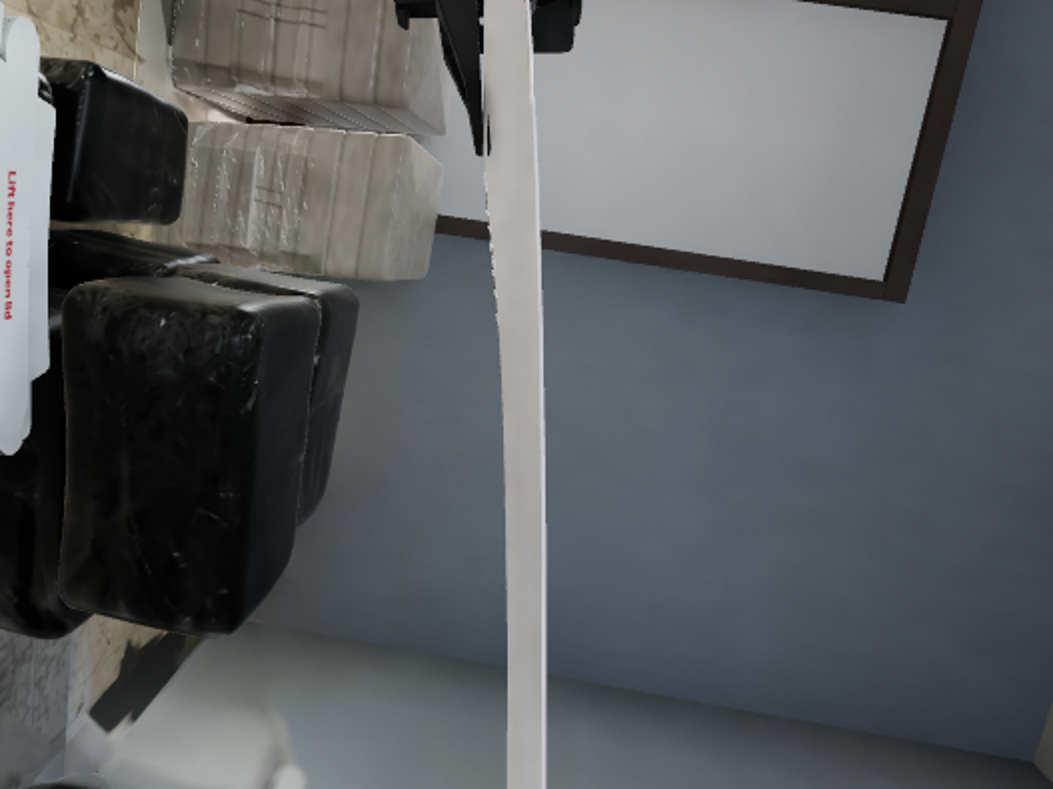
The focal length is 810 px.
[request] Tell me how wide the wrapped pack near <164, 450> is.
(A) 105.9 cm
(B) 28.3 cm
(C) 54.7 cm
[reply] (B)
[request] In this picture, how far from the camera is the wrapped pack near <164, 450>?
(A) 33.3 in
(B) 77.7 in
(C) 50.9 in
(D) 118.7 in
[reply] (A)
